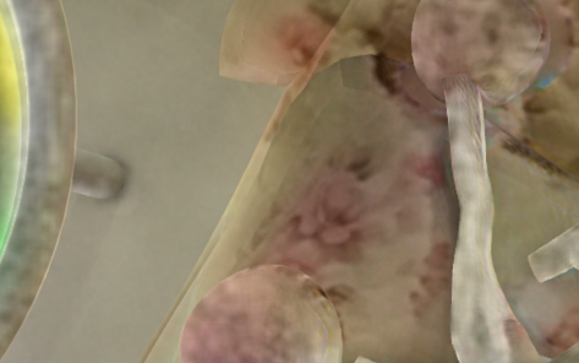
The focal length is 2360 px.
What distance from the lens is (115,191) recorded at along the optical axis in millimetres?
1782

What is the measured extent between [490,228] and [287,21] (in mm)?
214

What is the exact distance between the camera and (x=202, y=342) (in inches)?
48.59

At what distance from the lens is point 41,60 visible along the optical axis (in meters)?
1.285

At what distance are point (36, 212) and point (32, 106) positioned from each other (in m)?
0.059

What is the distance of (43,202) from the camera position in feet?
4.190

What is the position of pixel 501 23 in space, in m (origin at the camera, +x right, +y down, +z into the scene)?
(0.116, -0.086, 1.296)

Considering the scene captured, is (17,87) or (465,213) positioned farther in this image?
(17,87)

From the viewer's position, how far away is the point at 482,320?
1221 millimetres

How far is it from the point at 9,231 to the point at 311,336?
0.215 m

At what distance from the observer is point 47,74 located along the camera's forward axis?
50.54 inches

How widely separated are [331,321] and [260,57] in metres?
0.225

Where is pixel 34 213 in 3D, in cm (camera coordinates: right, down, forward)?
(-13.8, 1.8, 127.7)

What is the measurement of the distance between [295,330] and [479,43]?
0.197 metres

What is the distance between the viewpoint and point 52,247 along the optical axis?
1.282 meters

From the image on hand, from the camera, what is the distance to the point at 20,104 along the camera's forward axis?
136.3 centimetres

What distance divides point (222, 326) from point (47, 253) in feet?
0.380

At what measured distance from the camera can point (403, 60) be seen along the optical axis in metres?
1.366

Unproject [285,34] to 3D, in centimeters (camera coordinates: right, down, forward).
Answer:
(-0.2, -8.7, 139.7)
